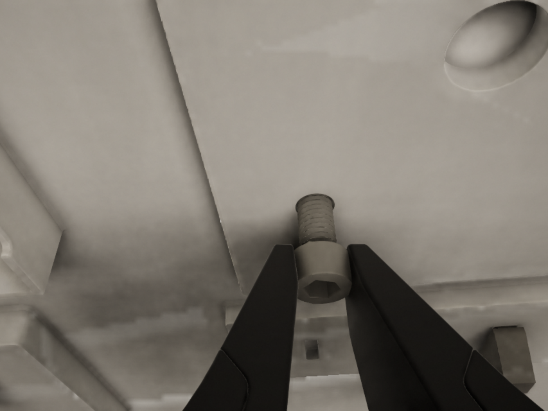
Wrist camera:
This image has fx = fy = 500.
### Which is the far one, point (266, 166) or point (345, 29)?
For point (266, 166) versus point (345, 29), the deeper object is point (266, 166).

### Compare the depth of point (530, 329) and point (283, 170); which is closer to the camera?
For point (530, 329) versus point (283, 170), closer to the camera is point (283, 170).

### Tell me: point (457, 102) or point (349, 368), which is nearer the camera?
Between point (457, 102) and point (349, 368), the one closer to the camera is point (457, 102).

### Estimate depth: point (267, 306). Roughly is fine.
The estimated depth of point (267, 306) from the camera is 8 cm.

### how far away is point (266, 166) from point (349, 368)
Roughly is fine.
Measured in 3D, the distance from point (349, 368) to point (266, 166) is 11 cm.

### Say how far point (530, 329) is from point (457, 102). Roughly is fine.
Straight-line distance, point (530, 329) to point (457, 102): 11 cm.

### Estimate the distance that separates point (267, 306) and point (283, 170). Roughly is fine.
As the crow flies, point (267, 306) to point (283, 170) is 3 cm.

